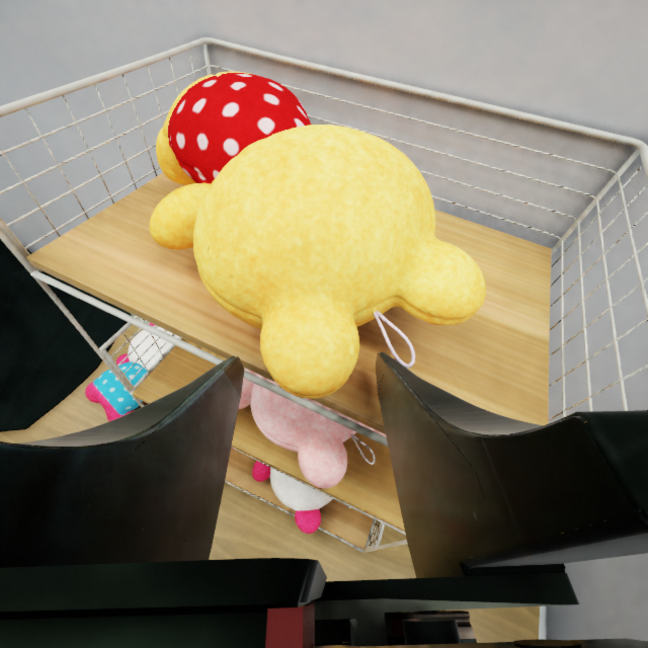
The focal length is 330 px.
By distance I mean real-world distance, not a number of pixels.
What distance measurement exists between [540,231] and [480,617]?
50.3 cm

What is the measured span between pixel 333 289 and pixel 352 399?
61mm

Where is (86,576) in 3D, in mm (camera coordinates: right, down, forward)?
(-18, 19, 25)

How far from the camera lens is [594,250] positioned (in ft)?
0.800

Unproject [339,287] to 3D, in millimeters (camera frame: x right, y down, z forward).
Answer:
(6, -13, 118)

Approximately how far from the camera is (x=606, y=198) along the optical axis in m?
0.218

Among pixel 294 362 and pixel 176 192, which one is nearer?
pixel 294 362

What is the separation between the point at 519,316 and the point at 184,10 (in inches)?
12.38

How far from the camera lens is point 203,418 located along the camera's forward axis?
10.7 cm

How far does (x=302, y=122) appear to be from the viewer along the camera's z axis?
0.167 m

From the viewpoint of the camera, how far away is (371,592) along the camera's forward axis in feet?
0.210

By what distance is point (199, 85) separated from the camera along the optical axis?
173mm

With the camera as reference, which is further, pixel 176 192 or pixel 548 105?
pixel 548 105

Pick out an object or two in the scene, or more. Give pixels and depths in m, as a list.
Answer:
- wooden shelf (112,250): 0.196 m
- yellow stuffed toy (275,242): 0.111 m

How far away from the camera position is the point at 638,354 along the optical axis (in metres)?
0.292

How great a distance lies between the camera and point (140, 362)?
53.7 centimetres

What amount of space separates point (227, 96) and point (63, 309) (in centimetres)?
17.4

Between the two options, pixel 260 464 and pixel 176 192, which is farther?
pixel 260 464
